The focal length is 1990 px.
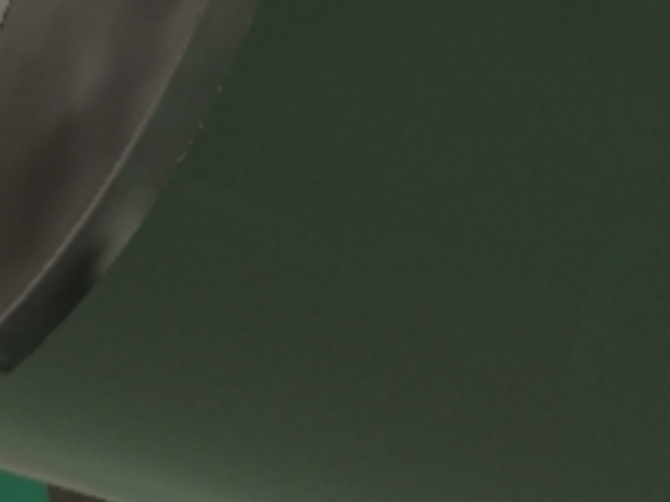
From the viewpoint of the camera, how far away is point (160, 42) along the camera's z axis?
20.0 cm

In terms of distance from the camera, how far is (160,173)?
20.1 cm

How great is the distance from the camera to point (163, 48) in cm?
19.9

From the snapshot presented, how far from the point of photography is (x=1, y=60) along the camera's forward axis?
0.740 feet

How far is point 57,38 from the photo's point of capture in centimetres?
21.7

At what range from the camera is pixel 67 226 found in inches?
7.96

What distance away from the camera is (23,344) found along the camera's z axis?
0.210m
